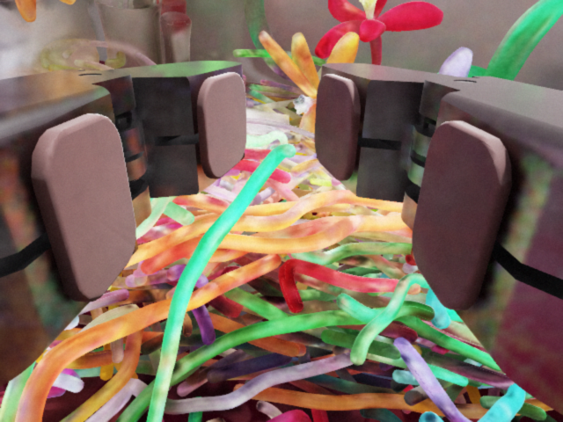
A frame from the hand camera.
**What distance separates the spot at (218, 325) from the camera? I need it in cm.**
about 16.2 cm

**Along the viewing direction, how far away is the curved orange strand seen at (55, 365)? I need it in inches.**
about 4.2 in

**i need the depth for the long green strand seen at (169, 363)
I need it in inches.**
about 5.2 in

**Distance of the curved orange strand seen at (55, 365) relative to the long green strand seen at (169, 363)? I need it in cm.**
about 3.6 cm

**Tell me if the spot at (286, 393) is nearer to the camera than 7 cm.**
nope

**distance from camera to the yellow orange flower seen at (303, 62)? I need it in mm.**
about 280 mm

